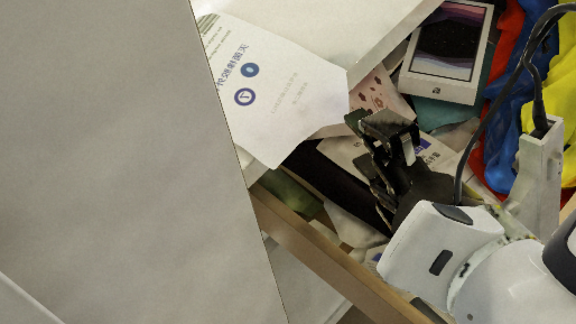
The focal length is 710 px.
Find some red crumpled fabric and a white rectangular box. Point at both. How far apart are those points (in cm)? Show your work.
Red crumpled fabric: at (508, 36), depth: about 93.1 cm
White rectangular box: at (440, 65), depth: about 89.9 cm
Offset across the image: about 10.2 cm
Depth offset = 93.1 - 89.9 = 3.2 cm
Straight-line distance = sqrt(offset across the image^2 + depth offset^2) = sqrt(10.2^2 + 3.2^2) = 10.7 cm
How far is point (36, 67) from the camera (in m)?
0.309
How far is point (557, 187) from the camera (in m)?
0.587
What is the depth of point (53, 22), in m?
0.301
